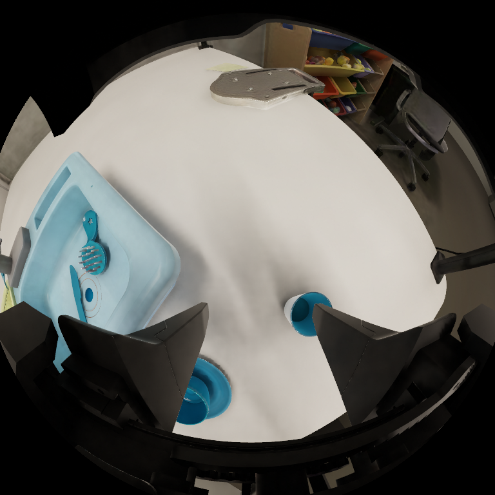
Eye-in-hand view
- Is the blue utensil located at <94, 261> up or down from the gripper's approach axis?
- Move up.
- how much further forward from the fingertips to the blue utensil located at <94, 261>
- 5.6 centimeters forward.
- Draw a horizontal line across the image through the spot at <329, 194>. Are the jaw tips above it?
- No.
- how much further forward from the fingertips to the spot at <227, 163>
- 17.0 centimeters forward.
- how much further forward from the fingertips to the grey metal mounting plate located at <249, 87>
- 23.9 centimeters forward.
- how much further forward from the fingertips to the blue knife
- 4.6 centimeters forward.
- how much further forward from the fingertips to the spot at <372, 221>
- 13.6 centimeters forward.
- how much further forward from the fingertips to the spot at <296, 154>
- 18.0 centimeters forward.
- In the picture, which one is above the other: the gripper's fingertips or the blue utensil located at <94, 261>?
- In the picture, the blue utensil located at <94, 261> is above the gripper's fingertips.
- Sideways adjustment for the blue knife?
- Close to 22.4 centimeters left.
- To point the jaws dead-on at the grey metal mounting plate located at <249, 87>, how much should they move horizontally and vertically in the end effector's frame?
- You'd move 0.6 centimeters left and 33.6 centimeters up.
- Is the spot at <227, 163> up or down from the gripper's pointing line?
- Move the gripper up.
